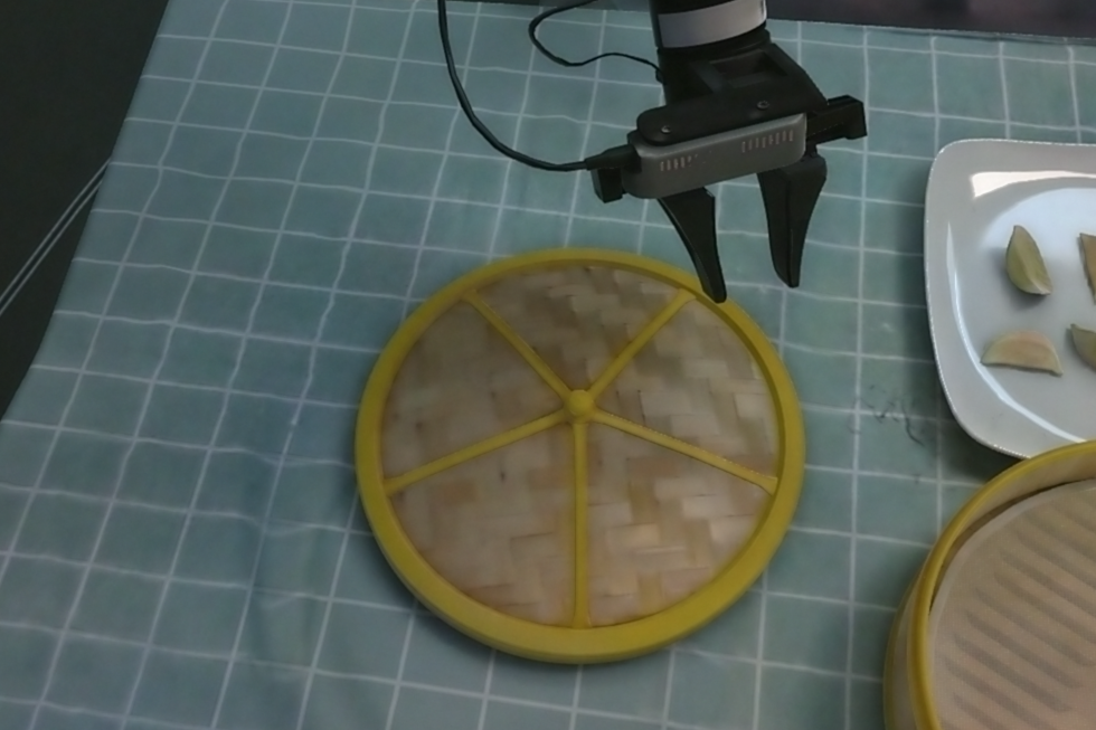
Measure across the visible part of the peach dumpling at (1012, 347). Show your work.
Actual size ≈ 3.9 cm
Edges: (987, 344), (1056, 354)
Size in pixels = √((1056 - 987)² + (354 - 344)²) = 70 px
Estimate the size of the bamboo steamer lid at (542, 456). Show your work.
Actual size ≈ 25.7 cm
Edges: (354, 456), (805, 456)
Size in pixels = 805 - 354 = 451 px
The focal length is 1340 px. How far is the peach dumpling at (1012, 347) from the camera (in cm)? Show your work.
Distance from the camera = focal length · actual size / size in pixels = 1340 · 3.9 / 70 = 74.7 cm
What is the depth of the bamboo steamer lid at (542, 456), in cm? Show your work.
Distance from the camera = focal length · actual size / size in pixels = 1340 · 25.7 / 451 = 76.4 cm
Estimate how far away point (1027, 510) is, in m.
0.726
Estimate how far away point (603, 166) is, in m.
0.596
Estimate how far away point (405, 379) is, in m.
0.798
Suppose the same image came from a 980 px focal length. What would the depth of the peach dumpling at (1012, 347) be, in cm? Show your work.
Distance from the camera = focal length · actual size / size in pixels = 980 · 3.9 / 70 = 54.6 cm
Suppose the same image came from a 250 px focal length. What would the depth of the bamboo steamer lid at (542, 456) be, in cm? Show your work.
Distance from the camera = focal length · actual size / size in pixels = 250 · 25.7 / 451 = 14.2 cm
